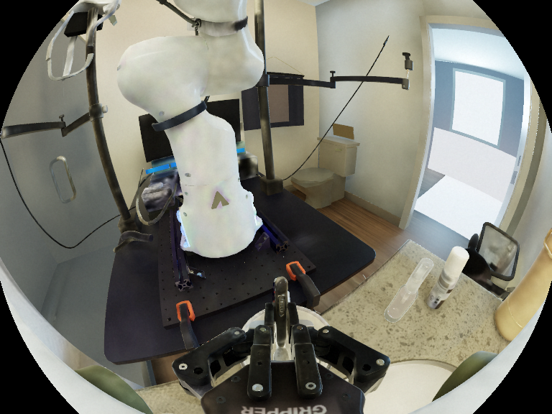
camera range to the point at <239, 269>	14.5in
straight-line distance the off-white cable near <147, 223> to the small cylindrical container near <440, 290>	23.5in
direct distance the point at <406, 183>–the point at <239, 79>	73.0in
the point at <393, 195> to the point at <239, 269> dist	74.5in
